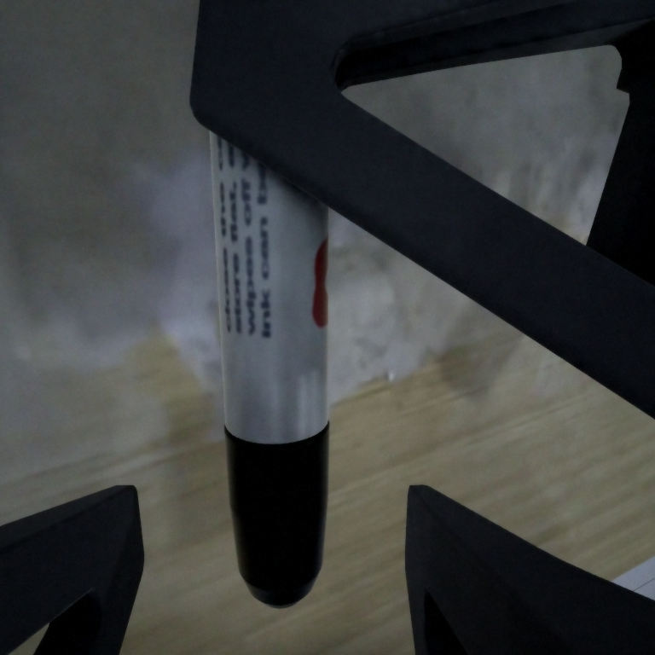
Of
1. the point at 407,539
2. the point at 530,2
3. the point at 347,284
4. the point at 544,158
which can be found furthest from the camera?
the point at 544,158

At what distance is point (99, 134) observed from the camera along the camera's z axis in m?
0.132

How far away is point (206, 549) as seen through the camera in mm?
173

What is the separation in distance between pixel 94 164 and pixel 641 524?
1.004 feet

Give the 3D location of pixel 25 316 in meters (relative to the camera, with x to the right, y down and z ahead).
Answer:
(-0.078, -0.003, 0.135)

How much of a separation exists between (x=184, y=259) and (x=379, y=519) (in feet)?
0.404

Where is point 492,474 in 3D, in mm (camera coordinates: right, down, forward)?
(70, 62, 221)

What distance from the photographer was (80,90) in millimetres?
128

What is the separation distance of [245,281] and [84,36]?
0.335 feet

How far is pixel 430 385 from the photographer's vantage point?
196 mm

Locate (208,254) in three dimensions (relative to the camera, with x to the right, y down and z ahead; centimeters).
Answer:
(-3.4, -2.1, 15.0)

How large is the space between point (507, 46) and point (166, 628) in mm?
189

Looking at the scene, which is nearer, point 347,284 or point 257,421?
point 257,421

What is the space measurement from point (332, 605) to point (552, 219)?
171mm

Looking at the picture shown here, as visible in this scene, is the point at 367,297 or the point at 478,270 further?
the point at 367,297

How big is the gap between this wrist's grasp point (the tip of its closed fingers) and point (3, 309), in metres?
0.098

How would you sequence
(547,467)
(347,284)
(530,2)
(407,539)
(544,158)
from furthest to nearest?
(547,467), (544,158), (347,284), (407,539), (530,2)

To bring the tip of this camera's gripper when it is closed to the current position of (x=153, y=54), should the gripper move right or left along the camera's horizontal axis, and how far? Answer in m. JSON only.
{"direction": "left", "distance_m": 0.036}

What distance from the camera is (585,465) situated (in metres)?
0.246

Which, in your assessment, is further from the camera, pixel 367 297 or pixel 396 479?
pixel 396 479

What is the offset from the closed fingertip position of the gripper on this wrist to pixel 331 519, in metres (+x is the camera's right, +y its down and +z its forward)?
(0.009, 0.041, 0.114)

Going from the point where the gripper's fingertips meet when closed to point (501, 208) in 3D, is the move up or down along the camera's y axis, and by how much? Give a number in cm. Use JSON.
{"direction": "up", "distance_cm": 4.1}

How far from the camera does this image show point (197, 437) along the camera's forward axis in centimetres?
16.2

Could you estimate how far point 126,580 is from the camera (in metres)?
0.072

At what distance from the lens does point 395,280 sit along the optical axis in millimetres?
178

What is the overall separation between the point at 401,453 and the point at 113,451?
101 mm

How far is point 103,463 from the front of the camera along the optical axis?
15.2 centimetres
